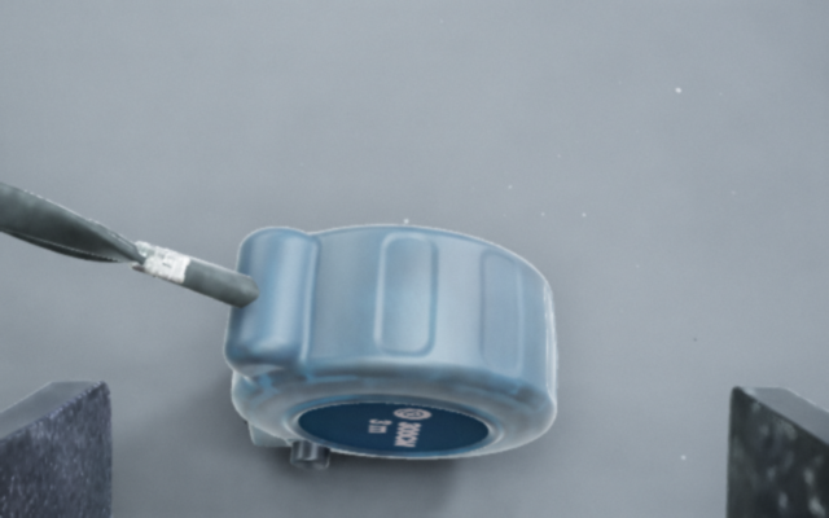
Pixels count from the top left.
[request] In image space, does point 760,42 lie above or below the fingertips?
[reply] Above
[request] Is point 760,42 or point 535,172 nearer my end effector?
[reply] Point 535,172
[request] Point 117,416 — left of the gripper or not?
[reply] Yep
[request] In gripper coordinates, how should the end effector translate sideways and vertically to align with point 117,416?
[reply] Left: 66mm; down: 15mm
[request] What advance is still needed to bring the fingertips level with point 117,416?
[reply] Approx. 58mm
